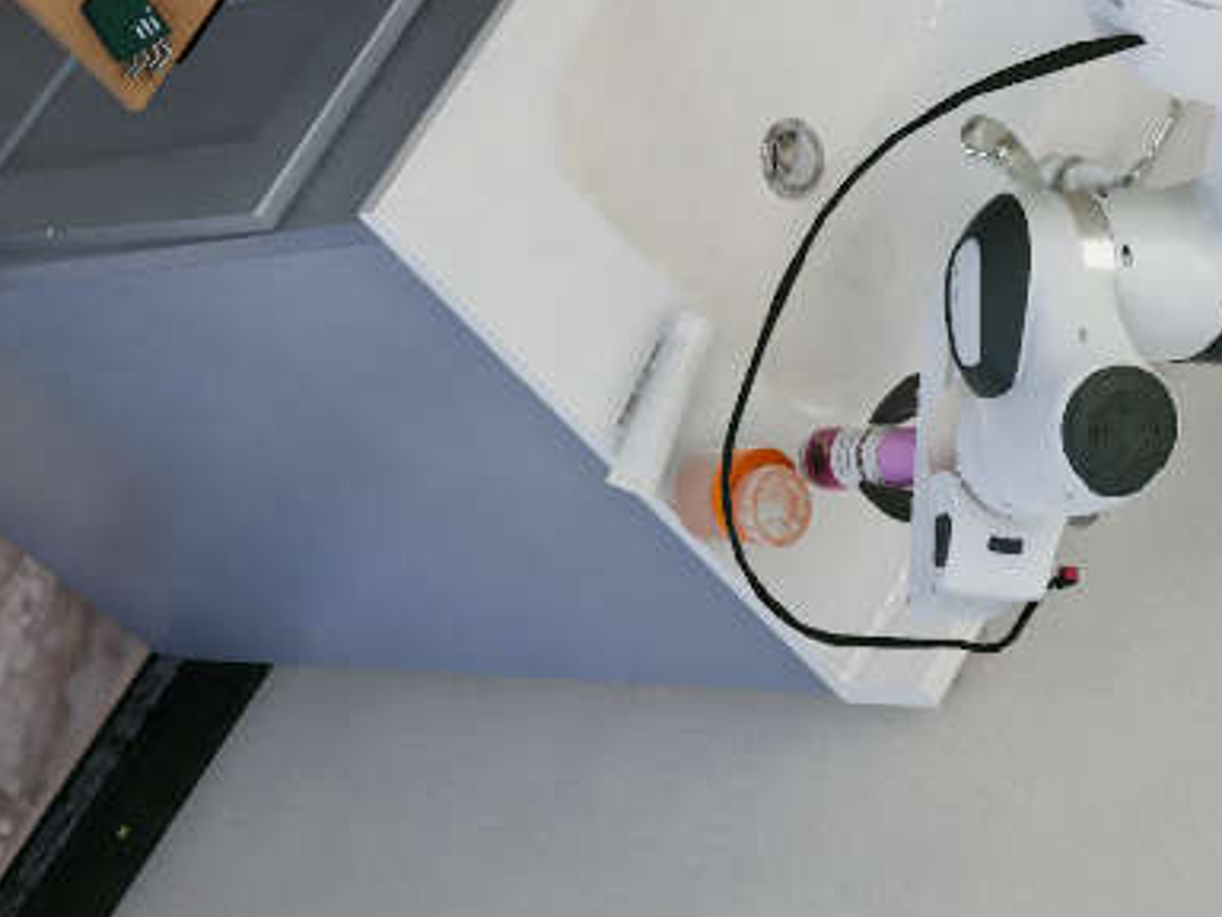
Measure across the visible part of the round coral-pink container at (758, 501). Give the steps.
Physical size ≈ 4.9 cm
Edge pixels: (771, 465), (771, 547)
Apparent size = 547 - 465 = 82 px
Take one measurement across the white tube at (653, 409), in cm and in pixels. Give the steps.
Physical size ≈ 9.6 cm
Edge pixels: (625, 489), (678, 341)
Apparent size = √((678 - 625)² + (489 - 341)²) = 157 px
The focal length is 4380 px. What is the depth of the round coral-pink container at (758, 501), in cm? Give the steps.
Depth = focal length × physical size / apparent size = 4380 × 4.9 / 82 = 261.7 cm
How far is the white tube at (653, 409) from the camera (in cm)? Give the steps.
Depth = focal length × physical size / apparent size = 4380 × 9.6 / 157 = 267.8 cm
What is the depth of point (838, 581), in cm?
277.4
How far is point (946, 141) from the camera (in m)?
2.947
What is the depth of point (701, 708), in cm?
291.6
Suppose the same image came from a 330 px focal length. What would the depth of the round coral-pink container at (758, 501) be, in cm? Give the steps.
Depth = focal length × physical size / apparent size = 330 × 4.9 / 82 = 19.7 cm
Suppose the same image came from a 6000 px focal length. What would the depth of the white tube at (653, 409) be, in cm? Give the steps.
Depth = focal length × physical size / apparent size = 6000 × 9.6 / 157 = 366.9 cm
